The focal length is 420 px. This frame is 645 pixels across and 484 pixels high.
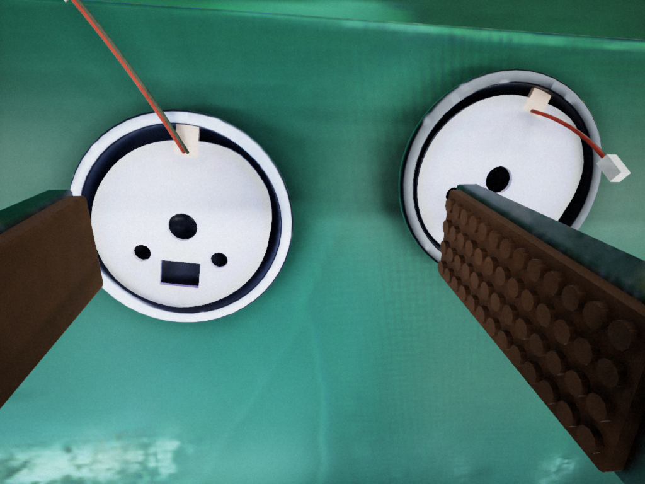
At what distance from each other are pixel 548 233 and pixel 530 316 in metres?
0.01

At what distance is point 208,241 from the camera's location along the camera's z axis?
132mm

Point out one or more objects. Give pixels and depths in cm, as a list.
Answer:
- wired disc [548, 172]: 13.8 cm

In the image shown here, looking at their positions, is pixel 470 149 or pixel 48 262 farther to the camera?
pixel 470 149

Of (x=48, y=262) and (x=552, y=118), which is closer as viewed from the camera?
(x=48, y=262)

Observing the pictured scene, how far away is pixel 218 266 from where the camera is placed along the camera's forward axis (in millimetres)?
137

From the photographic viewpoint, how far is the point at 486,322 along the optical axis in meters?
0.07

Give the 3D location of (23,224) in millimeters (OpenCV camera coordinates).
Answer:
(-47, -3, 66)

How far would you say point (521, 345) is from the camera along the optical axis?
64 millimetres

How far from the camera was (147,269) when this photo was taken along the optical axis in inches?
5.25

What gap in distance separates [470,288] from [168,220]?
0.300 ft

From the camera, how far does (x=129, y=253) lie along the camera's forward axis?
131 mm

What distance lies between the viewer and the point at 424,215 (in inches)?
5.42

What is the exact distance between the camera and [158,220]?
12.9cm

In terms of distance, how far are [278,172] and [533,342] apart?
0.09 m

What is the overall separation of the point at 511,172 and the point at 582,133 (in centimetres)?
2.4

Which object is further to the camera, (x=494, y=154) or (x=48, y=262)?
(x=494, y=154)

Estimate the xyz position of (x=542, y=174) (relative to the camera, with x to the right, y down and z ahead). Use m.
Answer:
(0.072, -0.022, 0.137)
